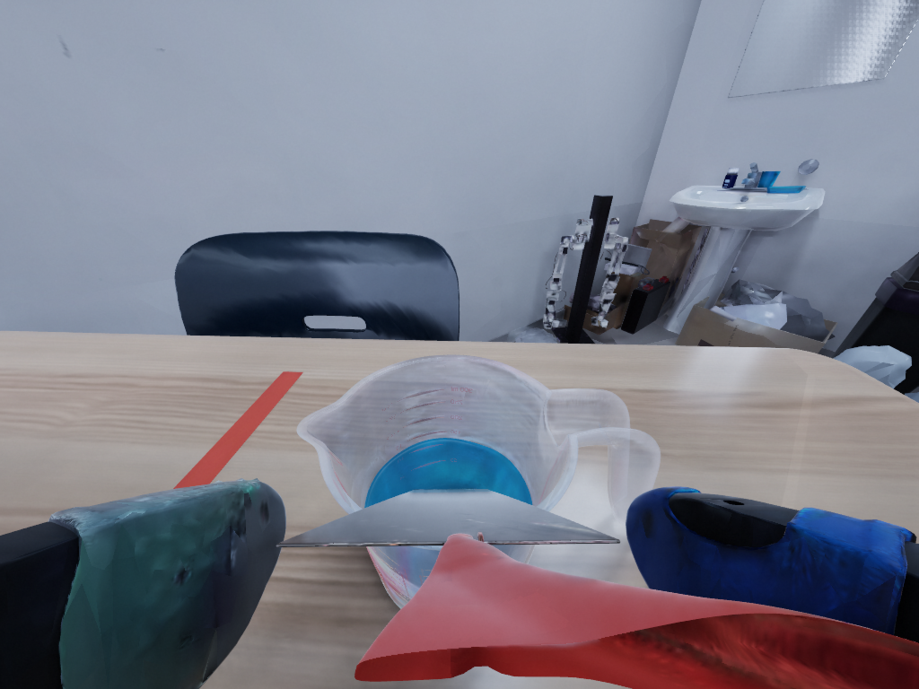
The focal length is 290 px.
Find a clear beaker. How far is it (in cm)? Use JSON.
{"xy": [393, 437], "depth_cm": 15.6}
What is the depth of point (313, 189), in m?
0.835
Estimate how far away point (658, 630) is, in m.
0.016
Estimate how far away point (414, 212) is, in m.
1.038
